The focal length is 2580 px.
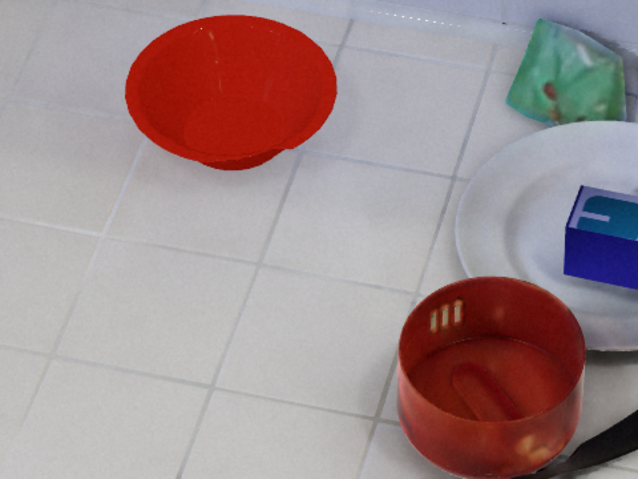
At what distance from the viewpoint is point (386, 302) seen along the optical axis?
1.751 metres

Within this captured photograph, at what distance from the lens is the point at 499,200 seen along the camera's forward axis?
179.0 centimetres

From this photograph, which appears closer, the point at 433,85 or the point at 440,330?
the point at 440,330

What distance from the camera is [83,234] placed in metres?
1.800

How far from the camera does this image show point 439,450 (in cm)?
162.3

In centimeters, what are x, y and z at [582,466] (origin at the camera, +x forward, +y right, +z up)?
(164.2, 16.8, -14.4)

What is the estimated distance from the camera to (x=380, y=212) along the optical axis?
1806 mm

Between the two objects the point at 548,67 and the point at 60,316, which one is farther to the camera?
the point at 548,67

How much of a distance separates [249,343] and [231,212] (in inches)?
4.77

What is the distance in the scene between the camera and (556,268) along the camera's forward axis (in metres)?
1.761

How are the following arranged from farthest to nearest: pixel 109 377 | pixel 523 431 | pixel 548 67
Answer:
pixel 548 67, pixel 109 377, pixel 523 431

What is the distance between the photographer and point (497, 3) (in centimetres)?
190.3

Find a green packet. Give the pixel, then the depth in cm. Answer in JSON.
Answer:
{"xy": [570, 79], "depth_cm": 186.6}

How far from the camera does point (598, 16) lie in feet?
6.188

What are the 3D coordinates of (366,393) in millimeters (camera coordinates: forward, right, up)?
(1699, 31, -101)

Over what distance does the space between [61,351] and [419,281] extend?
248 millimetres

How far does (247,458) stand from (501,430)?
6.94 inches

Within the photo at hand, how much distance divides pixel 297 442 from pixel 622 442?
0.688 ft
